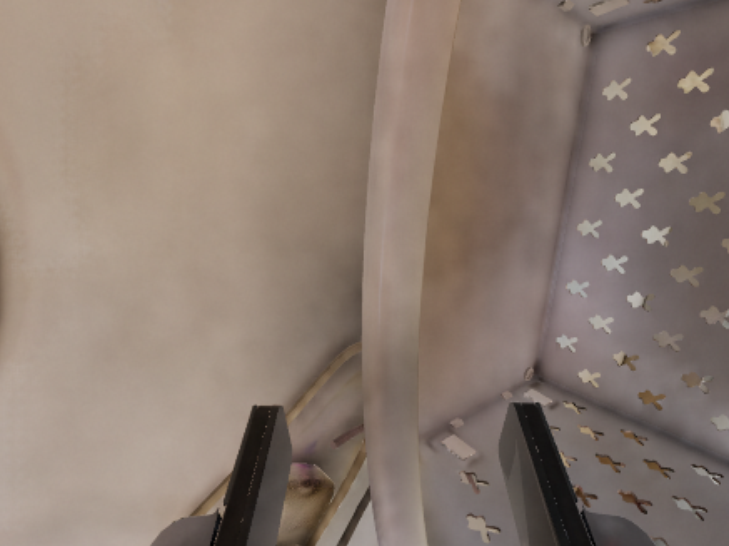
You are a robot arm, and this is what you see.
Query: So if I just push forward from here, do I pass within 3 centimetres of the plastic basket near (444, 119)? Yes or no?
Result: no
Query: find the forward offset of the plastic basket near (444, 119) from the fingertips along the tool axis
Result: 17.9 centimetres
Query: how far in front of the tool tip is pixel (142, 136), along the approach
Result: 8.9 centimetres
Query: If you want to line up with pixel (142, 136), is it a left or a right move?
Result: left
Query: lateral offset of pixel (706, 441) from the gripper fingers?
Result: right 24.4 centimetres
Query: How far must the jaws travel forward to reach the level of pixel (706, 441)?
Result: 12.1 centimetres
